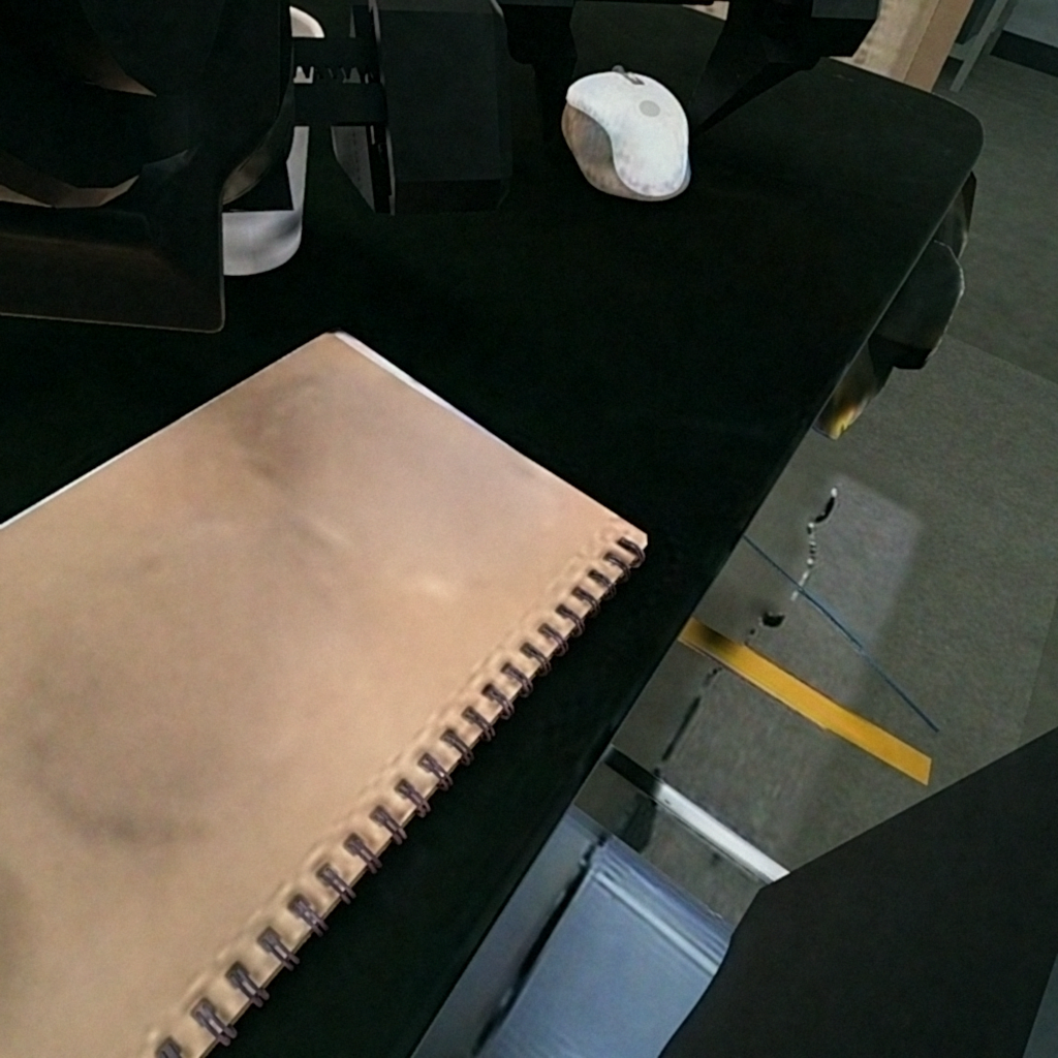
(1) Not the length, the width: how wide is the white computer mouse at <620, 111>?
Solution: 0.066 m.
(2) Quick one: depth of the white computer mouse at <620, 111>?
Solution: 0.358 m.
